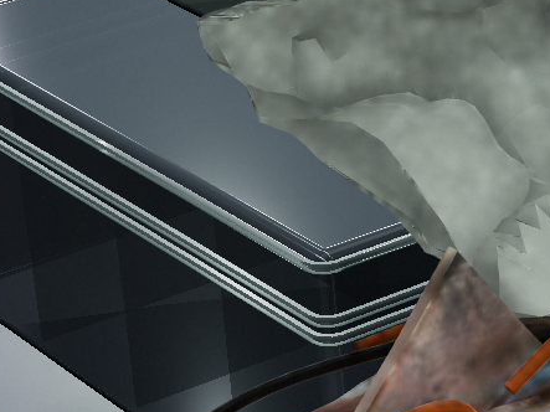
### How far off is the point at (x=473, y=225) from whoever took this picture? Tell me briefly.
410 millimeters from the camera.

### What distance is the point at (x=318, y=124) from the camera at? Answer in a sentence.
The depth is 429 millimeters.

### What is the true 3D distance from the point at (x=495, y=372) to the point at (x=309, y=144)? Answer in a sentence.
I get 51 millimeters.

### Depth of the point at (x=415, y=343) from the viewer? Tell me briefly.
391 millimeters, roughly.

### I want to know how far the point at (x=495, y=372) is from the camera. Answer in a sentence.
The camera is 402 millimeters from the point at (x=495, y=372).

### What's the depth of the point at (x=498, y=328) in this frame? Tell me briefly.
About 398 millimeters from the camera.

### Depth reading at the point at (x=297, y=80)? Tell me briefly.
Somewhere near 436 millimeters.

